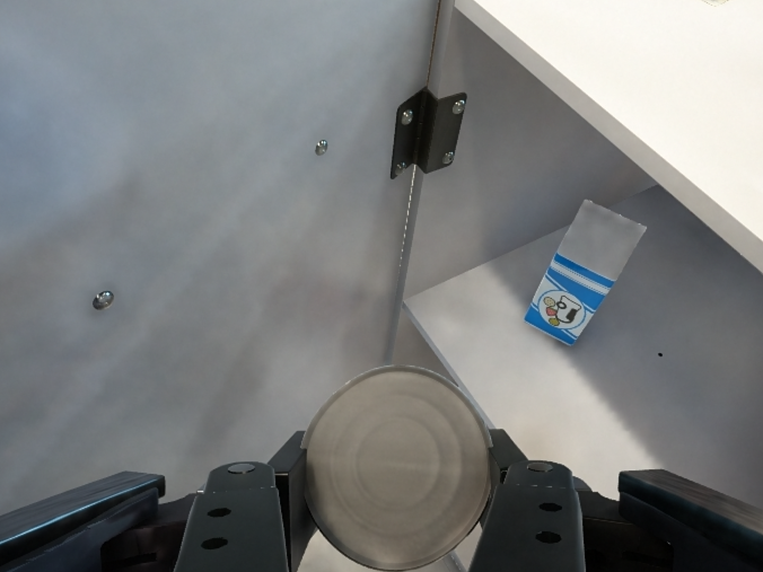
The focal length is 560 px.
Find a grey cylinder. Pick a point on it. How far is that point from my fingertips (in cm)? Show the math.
Where the fingertips would meet: at (400, 473), depth ≈ 14.8 cm
Grey cylinder: at (366, 437), depth ≈ 12.7 cm
Forward = object depth − fingertip depth = 12.7 − 14.8 = -2.1 cm
Right of the fingertips ≈ -0.7 cm
Down from the fingertips ≈ -1.5 cm
Distance = √(forward² + right² + down²) = √((-2.1)² + (-0.7)² + (-1.5)²) = 2.7 cm
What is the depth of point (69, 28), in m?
0.119
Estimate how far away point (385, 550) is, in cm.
11.8
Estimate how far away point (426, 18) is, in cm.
23.5
